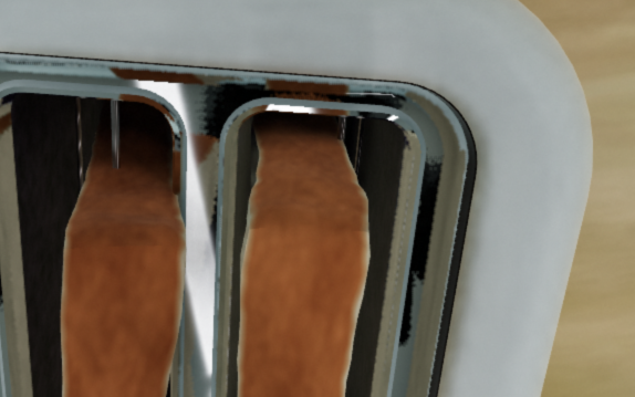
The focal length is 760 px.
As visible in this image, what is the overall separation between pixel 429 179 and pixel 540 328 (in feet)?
0.108

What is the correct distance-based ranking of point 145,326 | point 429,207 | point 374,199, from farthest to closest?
point 374,199 > point 429,207 > point 145,326

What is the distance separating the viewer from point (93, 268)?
0.104 metres

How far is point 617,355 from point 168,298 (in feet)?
0.873

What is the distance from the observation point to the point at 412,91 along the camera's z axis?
0.124 metres

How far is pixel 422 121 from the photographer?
12.8cm

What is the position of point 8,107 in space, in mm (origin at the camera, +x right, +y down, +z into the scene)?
(-54, -16, 133)

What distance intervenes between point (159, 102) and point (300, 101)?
2.3 cm

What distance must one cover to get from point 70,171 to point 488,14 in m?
0.108

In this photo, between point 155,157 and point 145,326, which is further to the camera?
point 155,157

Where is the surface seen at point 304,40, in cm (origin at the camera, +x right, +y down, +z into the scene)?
(-0.2, -2.3, 11.3)

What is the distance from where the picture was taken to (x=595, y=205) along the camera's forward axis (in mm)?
297

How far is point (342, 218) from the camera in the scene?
99 mm

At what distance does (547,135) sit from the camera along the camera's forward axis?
4.72 inches

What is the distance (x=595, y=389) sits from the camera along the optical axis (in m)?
0.329

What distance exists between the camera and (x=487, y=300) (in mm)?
130

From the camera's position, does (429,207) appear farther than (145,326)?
Yes

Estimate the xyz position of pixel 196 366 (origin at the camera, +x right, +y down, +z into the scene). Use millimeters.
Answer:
(-23, 32, 144)

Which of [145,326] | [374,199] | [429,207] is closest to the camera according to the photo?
[145,326]

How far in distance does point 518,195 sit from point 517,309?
2.1 cm

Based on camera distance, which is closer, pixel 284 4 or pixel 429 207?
pixel 284 4

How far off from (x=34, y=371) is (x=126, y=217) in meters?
0.066

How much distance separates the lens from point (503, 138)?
11.9 centimetres
